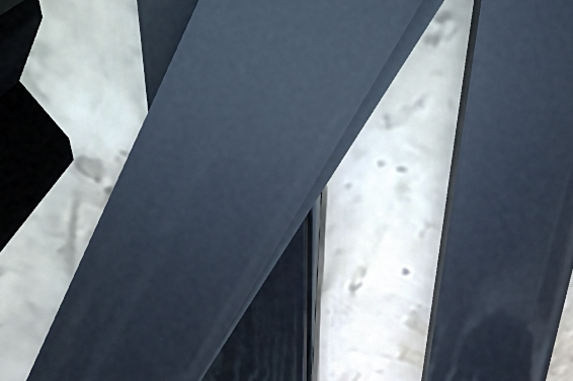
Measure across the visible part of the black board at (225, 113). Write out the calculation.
True span ≈ 4.8 cm
Edges: (163, 77), (320, 170)
Span in pixels = √((320 - 163)² + (170 - 77)²) = 182 px
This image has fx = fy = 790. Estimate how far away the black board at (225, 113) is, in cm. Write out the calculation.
Distance from the camera = focal length · true span / span in pixels = 790 · 4.8 / 182 = 20.8 cm
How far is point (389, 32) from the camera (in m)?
0.198
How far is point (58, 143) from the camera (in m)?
0.096
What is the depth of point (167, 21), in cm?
22.7
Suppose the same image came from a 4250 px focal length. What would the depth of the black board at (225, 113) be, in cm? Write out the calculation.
Distance from the camera = focal length · true span / span in pixels = 4250 · 4.8 / 182 = 112.1 cm
